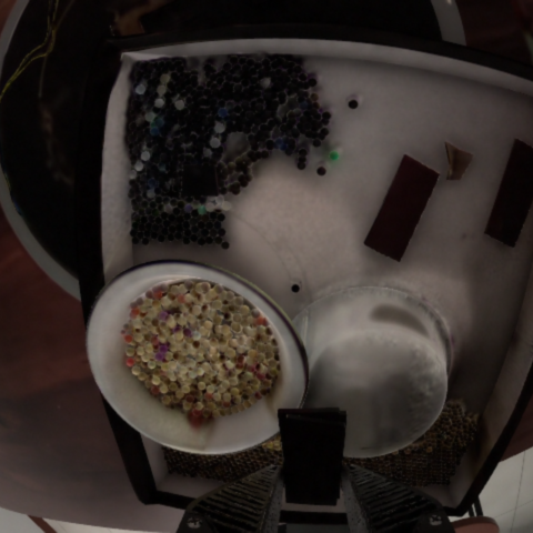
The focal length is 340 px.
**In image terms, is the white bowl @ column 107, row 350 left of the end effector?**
yes

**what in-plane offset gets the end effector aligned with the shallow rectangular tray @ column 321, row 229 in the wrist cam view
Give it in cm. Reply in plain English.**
The gripper is lined up with the shallow rectangular tray @ column 321, row 229 once it moves 0.5 cm to the right and 11.0 cm up.

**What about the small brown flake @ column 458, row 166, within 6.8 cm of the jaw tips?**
no

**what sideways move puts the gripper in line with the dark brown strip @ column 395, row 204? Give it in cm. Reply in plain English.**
The side offset from the fingertips to the dark brown strip @ column 395, row 204 works out to 4.2 cm to the right.

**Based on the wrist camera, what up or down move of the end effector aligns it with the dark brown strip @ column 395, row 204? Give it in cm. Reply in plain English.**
In the end effector's frame, the dark brown strip @ column 395, row 204's up/down displacement from the approach line is 12.2 cm up.

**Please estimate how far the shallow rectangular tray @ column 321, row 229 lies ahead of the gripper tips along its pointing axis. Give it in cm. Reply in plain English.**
The fingertips would draw even with the shallow rectangular tray @ column 321, row 229 after a forward move of 4.1 cm.

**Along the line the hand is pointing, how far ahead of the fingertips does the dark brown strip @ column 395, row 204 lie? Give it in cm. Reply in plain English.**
The gripper's remaining advance to be level with the dark brown strip @ column 395, row 204 is 3.5 cm.

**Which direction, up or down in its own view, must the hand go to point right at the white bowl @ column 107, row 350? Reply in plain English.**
In the camera picture, the jaws need to travel toward the white bowl @ column 107, row 350 by going up.

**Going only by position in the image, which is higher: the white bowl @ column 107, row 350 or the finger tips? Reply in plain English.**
In the image, the white bowl @ column 107, row 350 appears higher than the finger tips.

